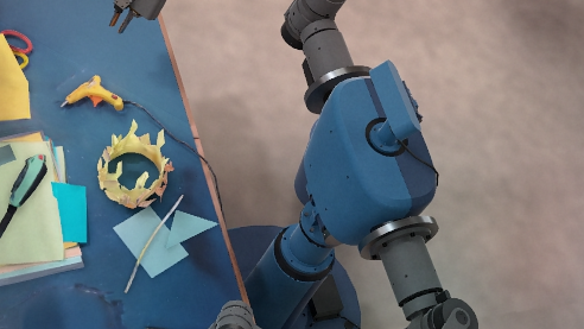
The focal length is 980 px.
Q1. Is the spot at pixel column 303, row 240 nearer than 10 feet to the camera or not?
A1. Yep

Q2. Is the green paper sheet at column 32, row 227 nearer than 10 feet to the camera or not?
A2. Yep

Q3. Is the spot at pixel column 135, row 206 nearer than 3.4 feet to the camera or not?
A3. Nope

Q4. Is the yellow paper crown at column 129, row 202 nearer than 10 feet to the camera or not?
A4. Yep

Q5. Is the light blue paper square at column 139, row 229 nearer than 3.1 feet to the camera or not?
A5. Nope

